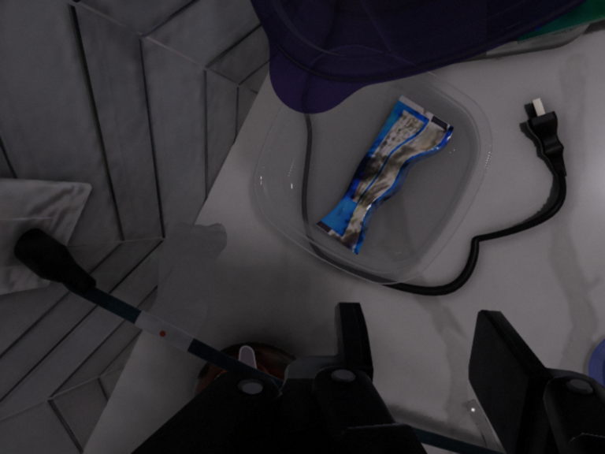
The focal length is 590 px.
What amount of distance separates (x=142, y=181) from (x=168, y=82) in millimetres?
80

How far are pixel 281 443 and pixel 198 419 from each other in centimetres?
1.8

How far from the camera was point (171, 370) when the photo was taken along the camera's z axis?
57.7 cm

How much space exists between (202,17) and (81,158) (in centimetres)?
12.7

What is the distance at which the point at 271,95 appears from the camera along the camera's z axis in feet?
1.762

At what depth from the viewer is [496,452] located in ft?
1.332

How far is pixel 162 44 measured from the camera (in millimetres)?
380

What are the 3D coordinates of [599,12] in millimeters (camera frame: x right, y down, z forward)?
(205, -148, 406)

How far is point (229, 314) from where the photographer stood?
1.826 feet

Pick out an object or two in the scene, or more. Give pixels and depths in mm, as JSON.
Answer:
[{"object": "dark teal cable", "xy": [181, 314], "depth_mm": 370}, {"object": "wrapped cereal bar", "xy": [411, 121], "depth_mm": 476}, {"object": "black plug cord", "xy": [547, 135], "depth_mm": 456}]

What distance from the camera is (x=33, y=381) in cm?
45.2

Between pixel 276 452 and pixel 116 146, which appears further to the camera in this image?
pixel 116 146

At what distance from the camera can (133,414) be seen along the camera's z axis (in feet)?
1.940

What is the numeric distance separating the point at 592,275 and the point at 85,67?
39.6 centimetres

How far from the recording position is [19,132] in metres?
0.311

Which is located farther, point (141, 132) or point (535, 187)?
point (535, 187)

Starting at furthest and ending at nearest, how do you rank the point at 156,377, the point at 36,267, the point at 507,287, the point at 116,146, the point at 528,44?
the point at 156,377 → the point at 507,287 → the point at 528,44 → the point at 116,146 → the point at 36,267

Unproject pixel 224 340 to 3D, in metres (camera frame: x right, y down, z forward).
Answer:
(-0.075, 0.108, 0.559)
